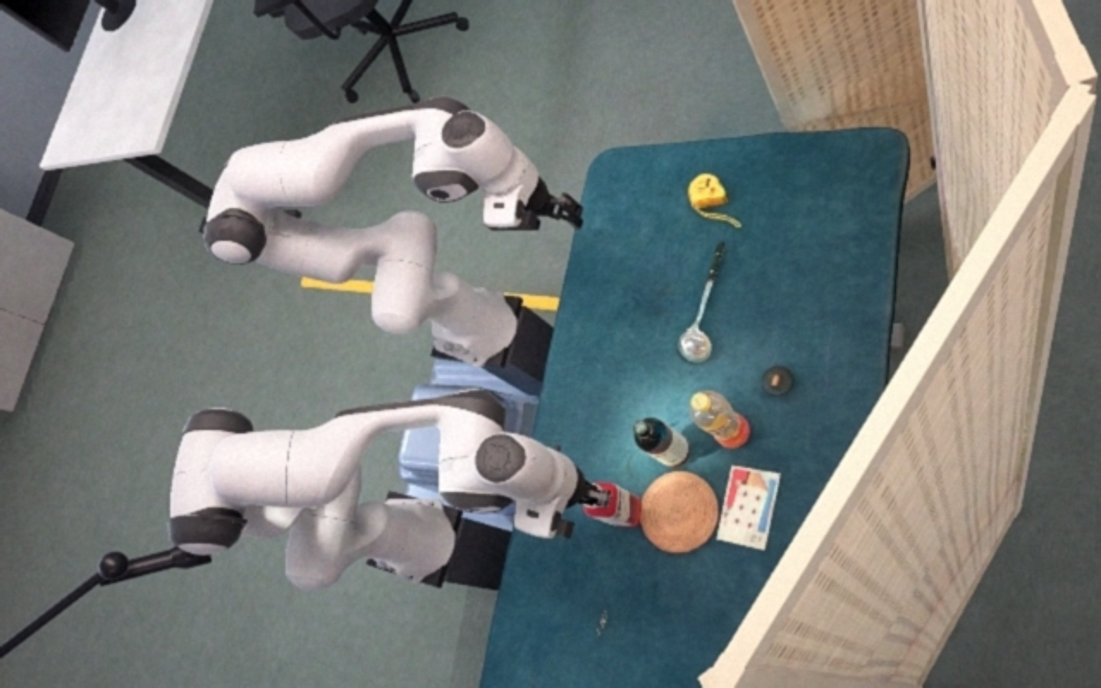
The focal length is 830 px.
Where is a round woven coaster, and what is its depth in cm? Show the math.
Pixel: (685, 494)
Opposite edges: (650, 541), (708, 483)
Apparent size = sqrt((708 - 650)^2 + (541 - 483)^2) = 82 px
Physical size ≈ 15.8 cm
Depth = focal length * physical size / apparent size = 830 * 15.8 / 82 = 159.9 cm
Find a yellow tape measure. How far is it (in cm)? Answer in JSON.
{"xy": [707, 188], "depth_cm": 176.8}
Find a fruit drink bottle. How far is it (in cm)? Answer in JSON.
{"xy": [730, 432], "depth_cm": 151.2}
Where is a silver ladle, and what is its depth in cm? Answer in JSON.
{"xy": [690, 348], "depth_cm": 166.3}
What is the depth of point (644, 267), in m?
1.82
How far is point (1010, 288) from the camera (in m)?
0.67
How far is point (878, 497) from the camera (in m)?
0.63
